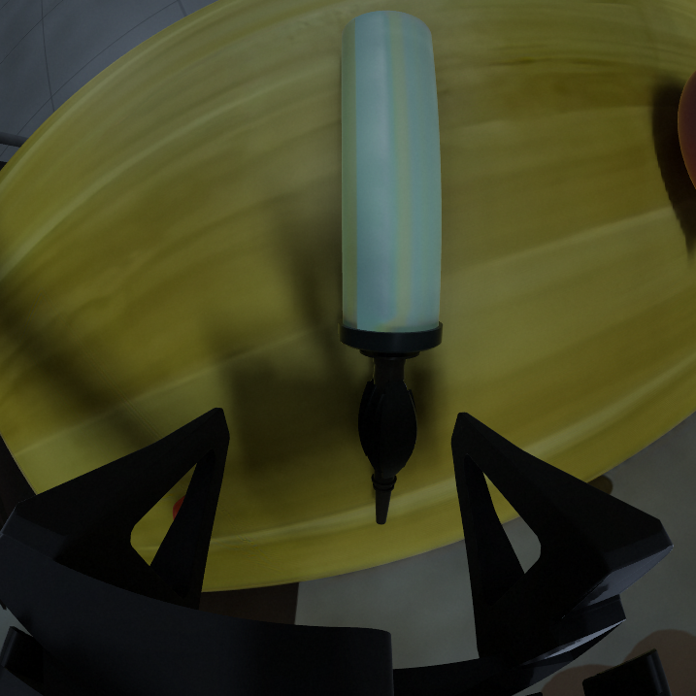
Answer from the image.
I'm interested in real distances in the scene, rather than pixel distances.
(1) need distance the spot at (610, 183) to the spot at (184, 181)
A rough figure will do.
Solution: Approximately 11 in.
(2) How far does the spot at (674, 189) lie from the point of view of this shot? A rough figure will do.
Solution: Approximately 7 in.
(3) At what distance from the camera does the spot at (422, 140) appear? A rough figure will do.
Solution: Approximately 5 in.
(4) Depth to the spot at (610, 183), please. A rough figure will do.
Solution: Approximately 7 in.
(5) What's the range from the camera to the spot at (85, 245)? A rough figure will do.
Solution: Approximately 7 in.
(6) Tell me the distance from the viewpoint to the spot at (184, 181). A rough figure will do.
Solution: Approximately 7 in.
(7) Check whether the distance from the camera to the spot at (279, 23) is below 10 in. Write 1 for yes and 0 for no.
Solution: 1
